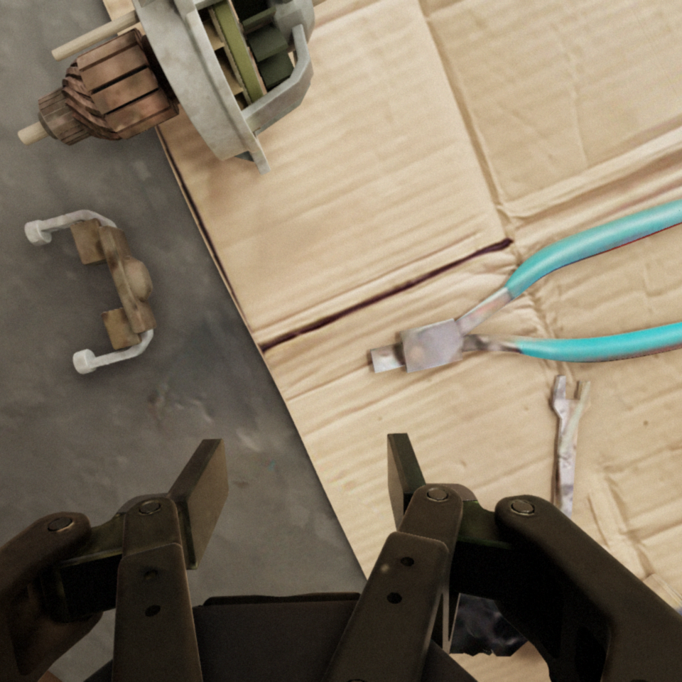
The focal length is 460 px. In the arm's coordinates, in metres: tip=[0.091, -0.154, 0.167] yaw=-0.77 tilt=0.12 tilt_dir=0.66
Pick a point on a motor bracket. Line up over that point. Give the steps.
Motor bracket: pixel (84, 227)
Where the gripper would land: (318, 375)
Offset right in the picture ≈ -0.138 m
Offset up in the picture ≈ 0.101 m
Picture right, in the arm's axes = (cos(yaw), sin(yaw)) = (cos(-0.77), sin(-0.77)) = (0.718, -0.696)
Picture up, in the arm's axes = (-sin(yaw), cos(yaw)) = (0.696, 0.718)
Move = offset right * picture right + offset up * picture up = -0.138 * (0.718, -0.696) + 0.101 * (0.696, 0.718) = (-0.029, 0.169) m
Goal = tip + move = (0.091, -0.154) + (-0.029, 0.169) = (0.062, 0.015) m
Distance to move = sqrt((-0.029)^2 + 0.169^2) = 0.171 m
Lined up before moving (within 0.02 m)? 0.171 >= 0.02, so no
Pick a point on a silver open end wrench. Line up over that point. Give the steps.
Silver open end wrench: pixel (567, 447)
Where the gripper would land: (318, 375)
Offset right in the picture ≈ 0.167 m
Offset up in the picture ≈ -0.057 m
Picture right, in the arm's axes = (cos(yaw), sin(yaw)) = (cos(-0.77), sin(-0.77)) = (0.718, -0.696)
Picture up, in the arm's axes = (-sin(yaw), cos(yaw)) = (0.696, 0.718)
Move = offset right * picture right + offset up * picture up = 0.167 * (0.718, -0.696) + (-0.057) * (0.696, 0.718) = (0.080, -0.157) m
Goal = tip + move = (0.091, -0.154) + (0.080, -0.157) = (0.171, -0.311) m
Distance to move = sqrt(0.080^2 + (-0.157)^2) = 0.176 m
Lined up before moving (within 0.02 m)? 0.176 >= 0.02, so no
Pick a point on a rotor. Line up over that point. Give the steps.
Rotor: pixel (107, 77)
Where the gripper would land: (318, 375)
Offset right in the picture ≈ -0.090 m
Offset up in the picture ≈ 0.162 m
Picture right, in the arm's axes = (cos(yaw), sin(yaw)) = (cos(-0.77), sin(-0.77)) = (0.718, -0.696)
Picture up, in the arm's axes = (-sin(yaw), cos(yaw)) = (0.696, 0.718)
Move = offset right * picture right + offset up * picture up = -0.090 * (0.718, -0.696) + 0.162 * (0.696, 0.718) = (0.048, 0.179) m
Goal = tip + move = (0.091, -0.154) + (0.048, 0.179) = (0.139, 0.025) m
Distance to move = sqrt(0.048^2 + 0.179^2) = 0.185 m
Lined up before moving (within 0.02 m)? 0.185 >= 0.02, so no
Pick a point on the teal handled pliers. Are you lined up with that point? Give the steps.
Teal handled pliers: pixel (411, 346)
Where the gripper would land: (318, 375)
Offset right in the picture ≈ 0.062 m
Offset up in the picture ≈ 0.018 m
Picture right, in the arm's axes = (cos(yaw), sin(yaw)) = (cos(-0.77), sin(-0.77)) = (0.718, -0.696)
Picture up, in the arm's axes = (-sin(yaw), cos(yaw)) = (0.696, 0.718)
Move = offset right * picture right + offset up * picture up = 0.062 * (0.718, -0.696) + 0.018 * (0.696, 0.718) = (0.057, -0.030) m
Goal = tip + move = (0.091, -0.154) + (0.057, -0.030) = (0.148, -0.184) m
Distance to move = sqrt(0.057^2 + (-0.030)^2) = 0.064 m
Lined up (within 0.02 m)? 0.064 >= 0.02, so no
